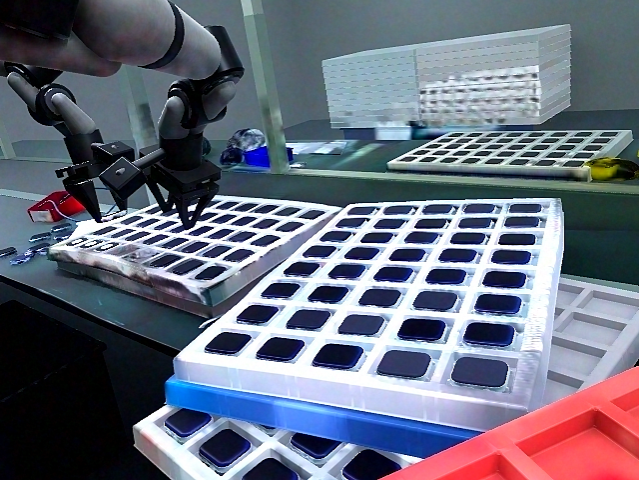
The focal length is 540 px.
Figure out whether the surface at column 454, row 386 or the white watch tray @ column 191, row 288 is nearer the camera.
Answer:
the surface at column 454, row 386
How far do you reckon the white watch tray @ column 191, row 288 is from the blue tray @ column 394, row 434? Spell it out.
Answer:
forty-two centimetres
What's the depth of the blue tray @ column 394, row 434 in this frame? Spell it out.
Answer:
forty-four centimetres
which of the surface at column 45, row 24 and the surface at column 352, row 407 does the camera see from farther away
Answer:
the surface at column 352, row 407
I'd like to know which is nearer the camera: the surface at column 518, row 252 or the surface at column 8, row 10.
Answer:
the surface at column 8, row 10
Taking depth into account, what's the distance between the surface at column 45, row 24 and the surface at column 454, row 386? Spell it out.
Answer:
thirty-nine centimetres
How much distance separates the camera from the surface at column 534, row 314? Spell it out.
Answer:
fifty-one centimetres
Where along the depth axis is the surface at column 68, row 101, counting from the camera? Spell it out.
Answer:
eighty-three centimetres
